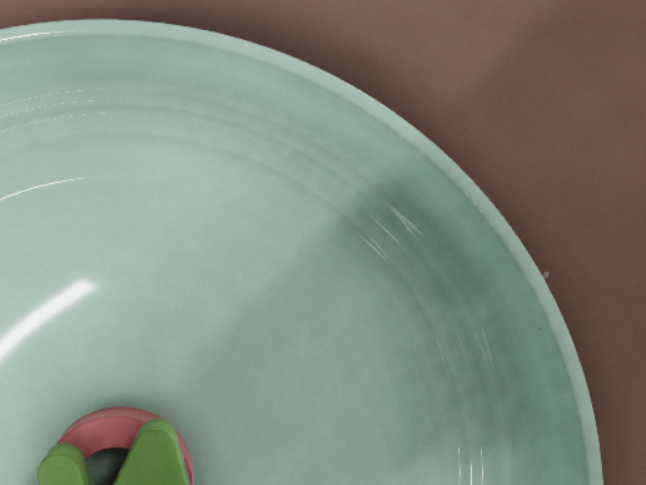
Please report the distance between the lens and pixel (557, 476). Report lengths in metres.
0.187 m

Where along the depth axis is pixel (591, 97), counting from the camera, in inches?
8.0 in

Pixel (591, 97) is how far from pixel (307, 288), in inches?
3.1 in

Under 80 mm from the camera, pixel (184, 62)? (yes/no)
No

